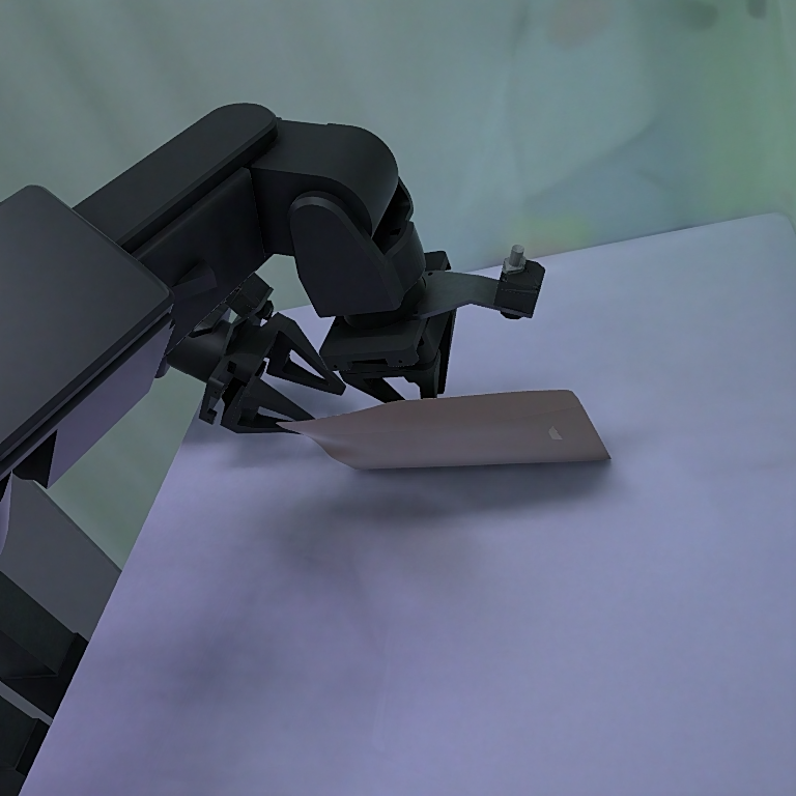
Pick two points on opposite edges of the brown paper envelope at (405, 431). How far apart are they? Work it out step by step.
Actual span ≈ 20.6 cm
Edge pixels: (305, 435), (592, 424)
Span in the image = √((592 − 305)² + (435 − 424)²) = 287 px
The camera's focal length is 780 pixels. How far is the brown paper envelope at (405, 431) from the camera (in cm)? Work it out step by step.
Depth = focal length × actual span ÷ span in the image = 780 × 20.6 ÷ 287 = 56.0 cm
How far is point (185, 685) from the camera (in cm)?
56.9
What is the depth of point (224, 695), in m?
0.55
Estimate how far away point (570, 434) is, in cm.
54.0
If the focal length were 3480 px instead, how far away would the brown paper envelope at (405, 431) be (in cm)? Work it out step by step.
Depth = focal length × actual span ÷ span in the image = 3480 × 20.6 ÷ 287 = 249.8 cm
